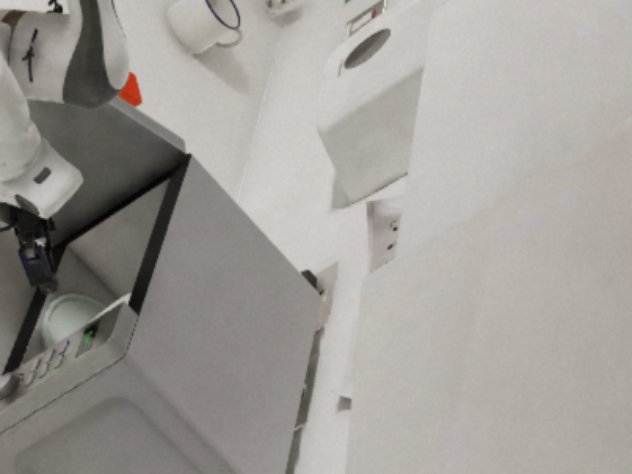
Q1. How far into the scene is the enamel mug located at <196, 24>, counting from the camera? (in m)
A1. The camera sees the enamel mug located at <196, 24> at a depth of 3.48 m.

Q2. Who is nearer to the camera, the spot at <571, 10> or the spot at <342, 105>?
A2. Of the spot at <571, 10> and the spot at <342, 105>, the shallower in depth is the spot at <571, 10>.

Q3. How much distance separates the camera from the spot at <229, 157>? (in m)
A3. From where the picture was taken, the spot at <229, 157> is about 3.44 m away.

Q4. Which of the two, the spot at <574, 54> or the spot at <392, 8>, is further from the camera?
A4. For the spot at <574, 54> versus the spot at <392, 8>, the deeper object is the spot at <392, 8>.

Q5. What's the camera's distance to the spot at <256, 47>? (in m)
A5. The spot at <256, 47> is at a depth of 3.73 m.

